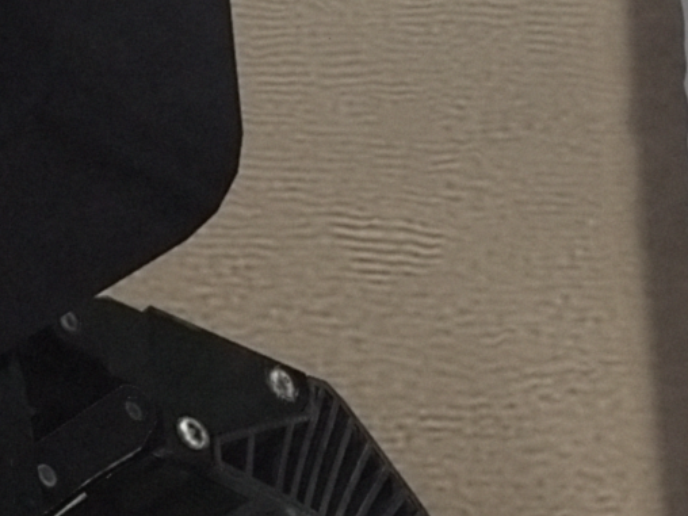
How far back from the lens is pixel (x=558, y=314)?

approximately 72.9 cm

If I'm looking through this camera, how far away is pixel (x=22, y=424)?

approximately 55.1 cm

How far is pixel (x=583, y=157) to pixel (x=329, y=179)?

approximately 4.5 cm

Depth of pixel (x=244, y=323) from the viewer?

approximately 72.3 cm

